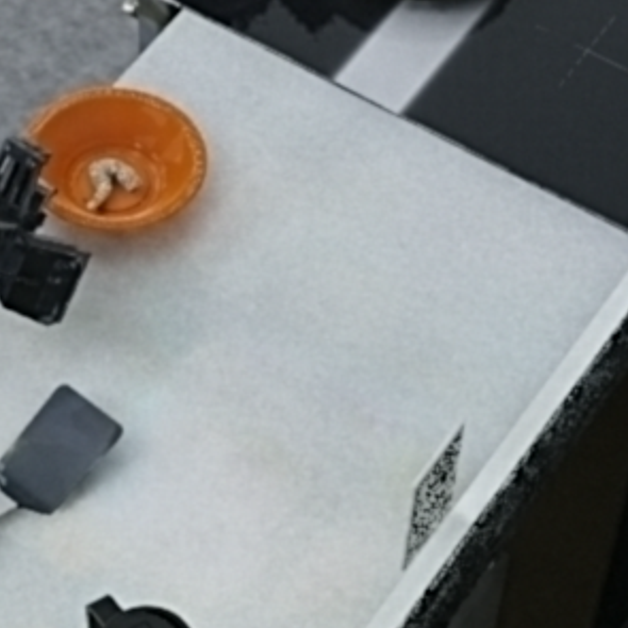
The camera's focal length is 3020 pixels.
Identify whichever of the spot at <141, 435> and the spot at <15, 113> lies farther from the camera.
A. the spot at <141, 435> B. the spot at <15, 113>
B. the spot at <15, 113>
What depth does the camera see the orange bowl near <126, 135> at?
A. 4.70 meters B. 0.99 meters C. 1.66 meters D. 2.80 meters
D. 2.80 meters
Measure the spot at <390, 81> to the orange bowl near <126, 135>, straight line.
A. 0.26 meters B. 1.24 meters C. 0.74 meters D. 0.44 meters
A. 0.26 meters
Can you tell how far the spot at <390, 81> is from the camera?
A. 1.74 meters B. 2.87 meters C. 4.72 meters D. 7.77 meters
B. 2.87 meters
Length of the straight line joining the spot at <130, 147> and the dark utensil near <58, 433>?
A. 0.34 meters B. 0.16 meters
A. 0.34 meters
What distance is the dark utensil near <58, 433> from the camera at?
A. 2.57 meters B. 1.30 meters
A. 2.57 meters
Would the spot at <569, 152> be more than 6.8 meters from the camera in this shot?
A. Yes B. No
B. No
